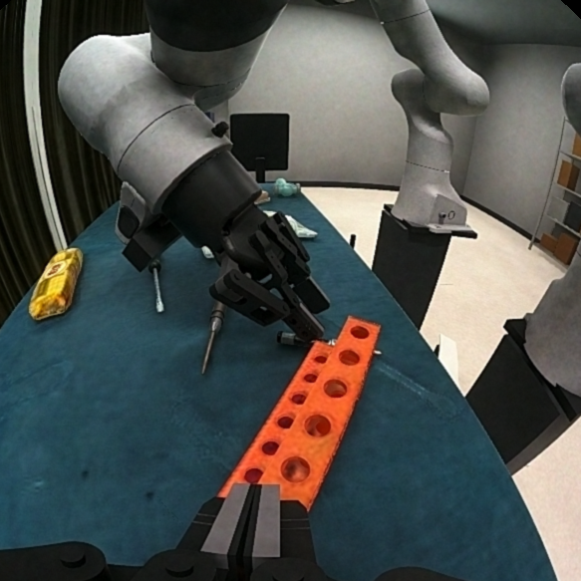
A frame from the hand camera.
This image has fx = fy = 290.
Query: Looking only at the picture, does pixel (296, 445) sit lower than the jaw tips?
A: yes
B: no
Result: B
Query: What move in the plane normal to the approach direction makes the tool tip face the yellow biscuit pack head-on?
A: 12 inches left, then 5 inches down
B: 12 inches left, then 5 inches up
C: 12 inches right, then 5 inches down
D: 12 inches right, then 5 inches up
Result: B
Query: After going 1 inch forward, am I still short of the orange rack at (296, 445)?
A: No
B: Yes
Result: B
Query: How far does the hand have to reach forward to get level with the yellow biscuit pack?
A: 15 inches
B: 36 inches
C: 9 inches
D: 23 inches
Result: C
